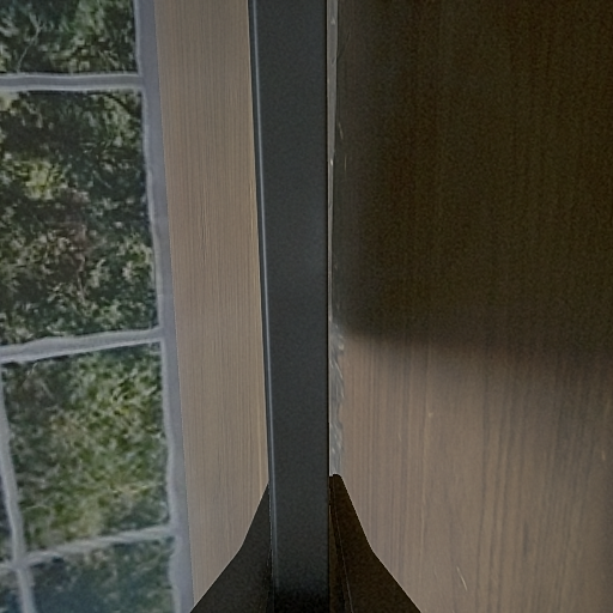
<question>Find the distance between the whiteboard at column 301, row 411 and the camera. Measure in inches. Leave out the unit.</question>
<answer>4.6</answer>
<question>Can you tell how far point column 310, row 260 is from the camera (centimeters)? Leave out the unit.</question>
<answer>10.8</answer>
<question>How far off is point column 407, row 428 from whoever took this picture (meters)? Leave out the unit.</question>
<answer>0.314</answer>
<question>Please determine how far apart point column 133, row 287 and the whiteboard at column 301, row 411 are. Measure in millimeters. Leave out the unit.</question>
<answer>497</answer>
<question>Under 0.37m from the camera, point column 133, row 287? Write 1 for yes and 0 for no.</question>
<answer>0</answer>
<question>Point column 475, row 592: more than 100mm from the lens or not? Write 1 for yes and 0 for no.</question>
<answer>1</answer>
